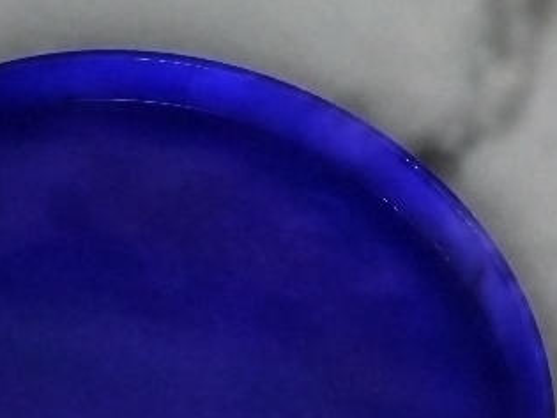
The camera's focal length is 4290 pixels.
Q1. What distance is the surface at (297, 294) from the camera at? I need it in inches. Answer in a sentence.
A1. I'd say 18.7 inches.

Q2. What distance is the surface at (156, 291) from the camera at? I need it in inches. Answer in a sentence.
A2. I'd say 18.6 inches.

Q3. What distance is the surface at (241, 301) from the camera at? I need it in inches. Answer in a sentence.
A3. I'd say 18.7 inches.

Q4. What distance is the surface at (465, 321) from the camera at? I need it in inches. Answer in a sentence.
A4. I'd say 18.9 inches.

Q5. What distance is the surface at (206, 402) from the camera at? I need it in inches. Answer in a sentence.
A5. I'd say 18.3 inches.

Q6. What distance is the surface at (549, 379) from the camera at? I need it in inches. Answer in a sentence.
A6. I'd say 18.4 inches.

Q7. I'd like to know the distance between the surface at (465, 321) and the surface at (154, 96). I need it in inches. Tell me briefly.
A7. 1.7 inches or so.

